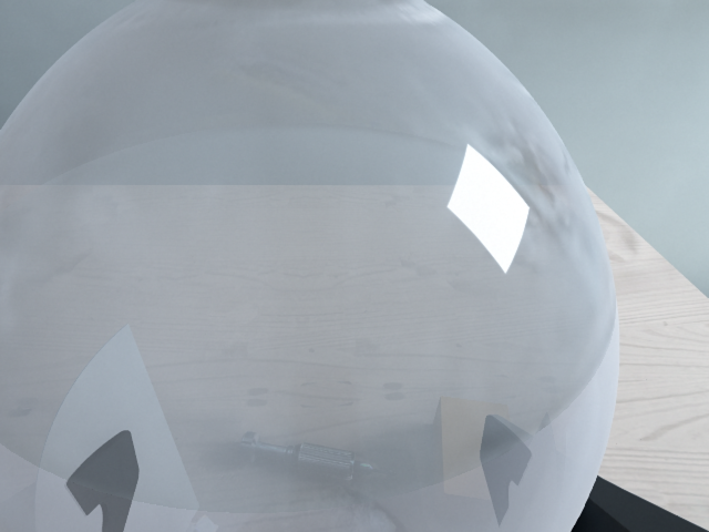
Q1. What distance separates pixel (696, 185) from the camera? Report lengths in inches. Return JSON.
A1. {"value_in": 42.1}

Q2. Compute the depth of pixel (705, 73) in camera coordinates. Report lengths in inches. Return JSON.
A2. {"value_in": 35.3}

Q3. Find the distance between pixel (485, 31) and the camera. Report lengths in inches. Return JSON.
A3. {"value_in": 32.1}

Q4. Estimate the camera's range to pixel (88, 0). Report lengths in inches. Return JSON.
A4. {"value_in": 28.9}

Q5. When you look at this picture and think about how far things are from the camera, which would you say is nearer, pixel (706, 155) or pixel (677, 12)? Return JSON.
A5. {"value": "pixel (677, 12)"}

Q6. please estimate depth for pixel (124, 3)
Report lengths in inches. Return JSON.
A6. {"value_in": 29.2}

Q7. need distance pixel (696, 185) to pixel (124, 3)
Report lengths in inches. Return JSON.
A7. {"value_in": 52.3}

